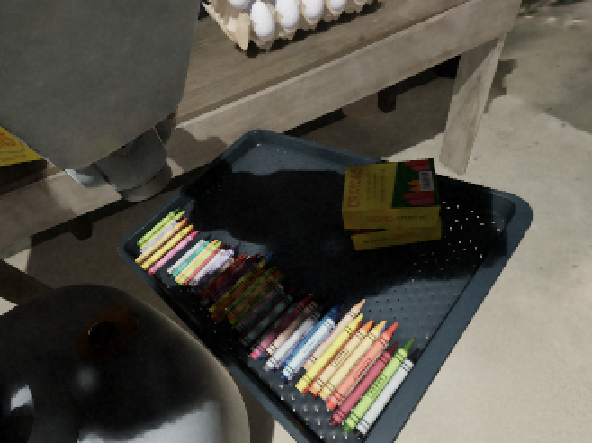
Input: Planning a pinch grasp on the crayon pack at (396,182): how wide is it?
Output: 8.9 cm
